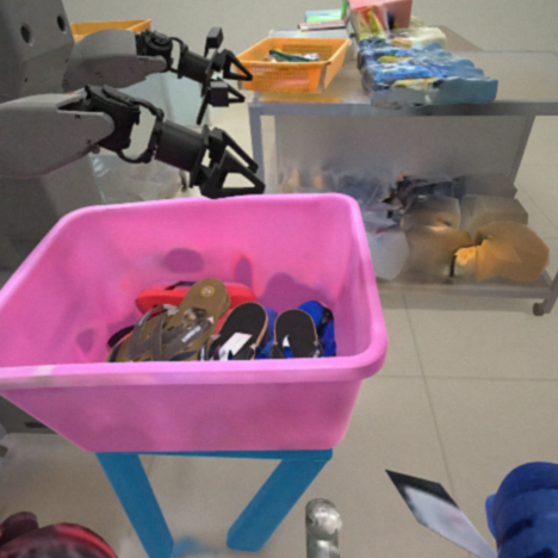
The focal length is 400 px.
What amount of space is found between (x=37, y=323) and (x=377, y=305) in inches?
20.39

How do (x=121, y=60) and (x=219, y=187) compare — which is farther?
(x=121, y=60)

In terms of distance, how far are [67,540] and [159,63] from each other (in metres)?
0.969

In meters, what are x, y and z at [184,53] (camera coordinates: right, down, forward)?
(-0.216, -0.514, 0.926)

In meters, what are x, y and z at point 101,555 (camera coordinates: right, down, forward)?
(-0.093, 0.146, 0.213)

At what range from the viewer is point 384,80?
105.1 centimetres

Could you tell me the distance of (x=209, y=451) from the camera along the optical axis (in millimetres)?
661

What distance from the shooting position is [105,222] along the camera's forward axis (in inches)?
30.40

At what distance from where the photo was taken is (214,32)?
34.82 inches

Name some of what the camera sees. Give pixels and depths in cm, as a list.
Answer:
- orange basket [328,56]: 132.5 cm
- pale packs [398,41]: 131.3 cm
- blue stool [124,478]: 72.9 cm
- brown flip flop [211,298]: 76.6 cm
- blue packs [380,79]: 105.6 cm

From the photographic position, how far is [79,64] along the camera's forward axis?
35.52 inches

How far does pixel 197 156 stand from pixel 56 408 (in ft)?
1.278

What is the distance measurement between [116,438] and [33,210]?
1.717 ft

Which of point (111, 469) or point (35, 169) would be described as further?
point (111, 469)

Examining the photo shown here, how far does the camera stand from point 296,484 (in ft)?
2.345

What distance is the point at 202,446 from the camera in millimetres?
629

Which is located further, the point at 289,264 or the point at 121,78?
the point at 121,78

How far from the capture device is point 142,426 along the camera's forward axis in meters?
0.576
